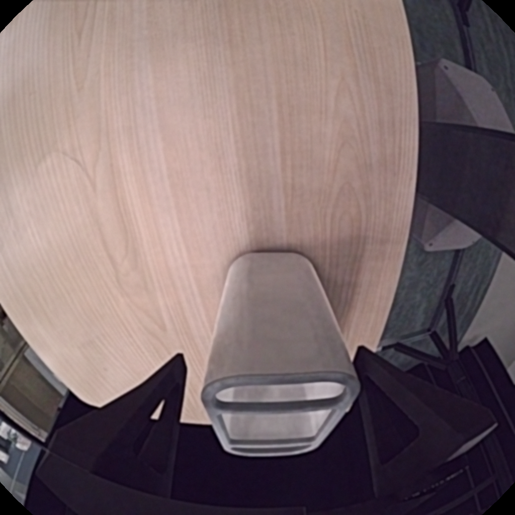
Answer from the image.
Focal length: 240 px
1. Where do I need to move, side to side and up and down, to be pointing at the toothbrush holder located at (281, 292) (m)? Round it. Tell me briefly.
Shift 0.01 m to the right and 0.02 m up.
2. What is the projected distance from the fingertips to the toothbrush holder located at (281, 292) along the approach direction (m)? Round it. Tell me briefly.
Approximately 0.03 m.
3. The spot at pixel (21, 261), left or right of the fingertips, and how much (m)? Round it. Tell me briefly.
For the spot at pixel (21, 261): 0.30 m to the left.
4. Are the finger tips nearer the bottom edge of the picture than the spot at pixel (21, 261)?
Yes.
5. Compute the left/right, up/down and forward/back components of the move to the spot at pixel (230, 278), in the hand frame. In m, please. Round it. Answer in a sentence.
Shift 0.03 m to the left, 0.01 m up and 0.06 m forward.
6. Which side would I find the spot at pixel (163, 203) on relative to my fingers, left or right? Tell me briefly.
Going by the photo, left.
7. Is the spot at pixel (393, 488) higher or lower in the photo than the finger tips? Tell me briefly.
The spot at pixel (393, 488) is lower in the photo.
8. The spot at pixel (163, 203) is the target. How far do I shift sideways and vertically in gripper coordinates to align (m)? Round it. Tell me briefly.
Go 0.08 m to the left and 0.06 m up.
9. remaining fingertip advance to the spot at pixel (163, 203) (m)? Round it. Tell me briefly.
Estimated 0.09 m.
